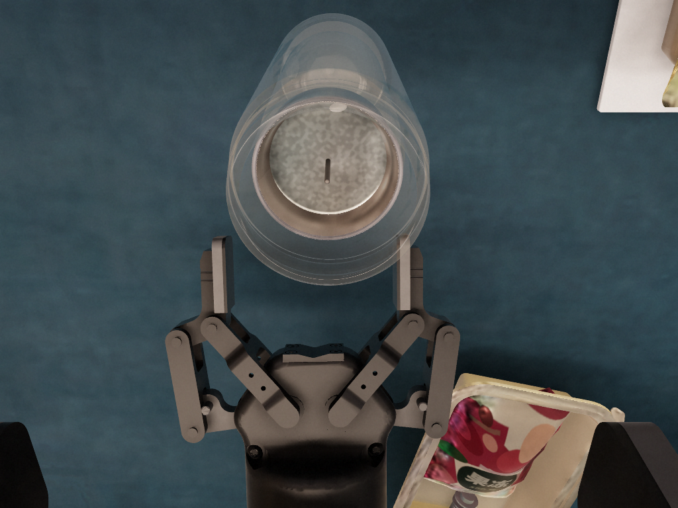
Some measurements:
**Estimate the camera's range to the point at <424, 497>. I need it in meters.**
0.503

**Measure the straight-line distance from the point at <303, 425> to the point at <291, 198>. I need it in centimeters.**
13.9

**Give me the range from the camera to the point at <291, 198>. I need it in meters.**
0.215

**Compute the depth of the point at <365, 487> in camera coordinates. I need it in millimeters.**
287

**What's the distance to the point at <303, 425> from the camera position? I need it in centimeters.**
30.1

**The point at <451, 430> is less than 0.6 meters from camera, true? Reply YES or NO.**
YES

